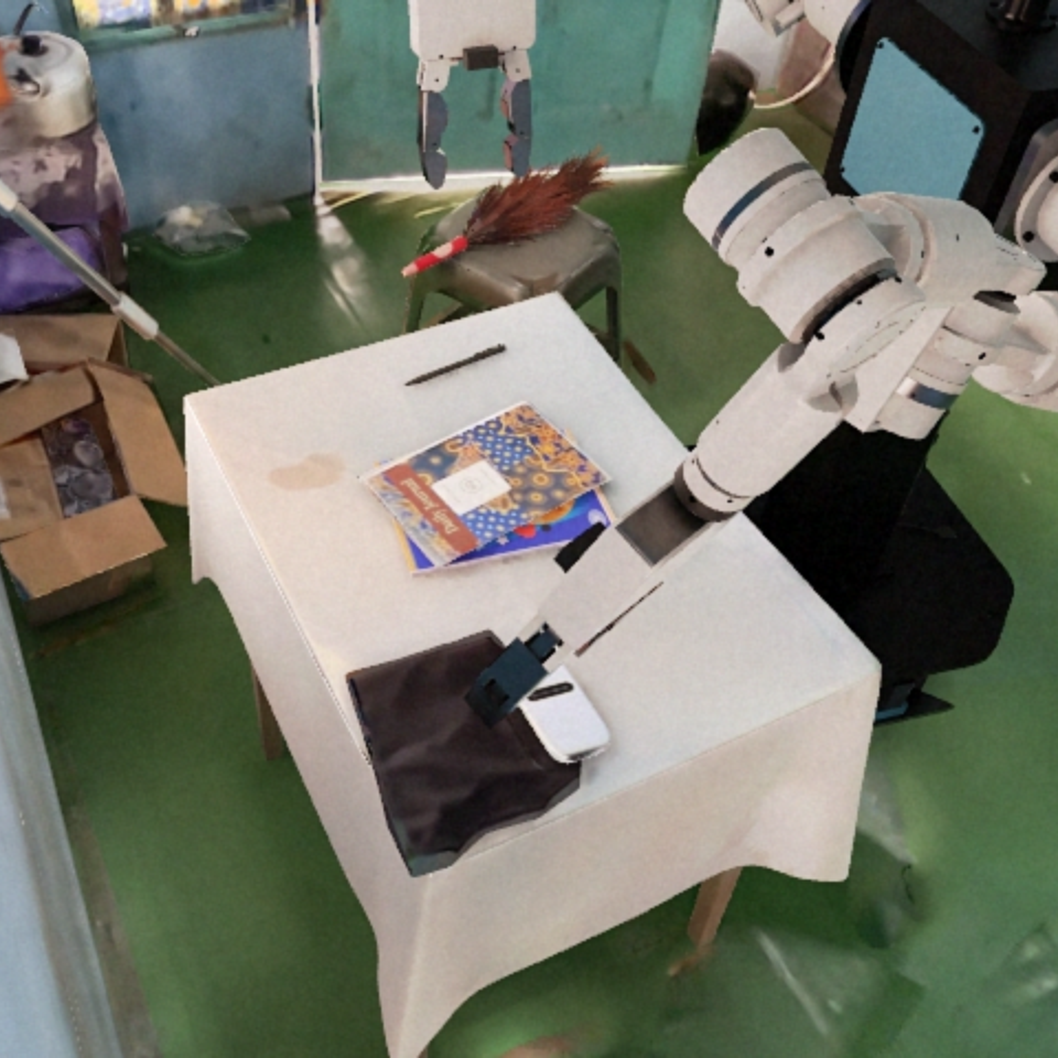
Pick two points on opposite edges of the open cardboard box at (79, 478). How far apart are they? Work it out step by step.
Physical span ≈ 43.2 cm
Endpoints: (42, 374), (121, 594)
Span in pixels = √((121 − 42)² + (594 − 374)²) = 234 px
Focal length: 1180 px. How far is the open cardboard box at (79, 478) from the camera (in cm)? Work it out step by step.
Depth = focal length × physical span ÷ span in pixels = 1180 × 43.2 ÷ 234 = 217.8 cm
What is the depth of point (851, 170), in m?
1.43
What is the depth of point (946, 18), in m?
1.24
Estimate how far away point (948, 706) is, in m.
1.79
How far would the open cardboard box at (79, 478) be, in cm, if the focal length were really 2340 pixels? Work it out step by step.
Depth = focal length × physical span ÷ span in pixels = 2340 × 43.2 ÷ 234 = 432.0 cm
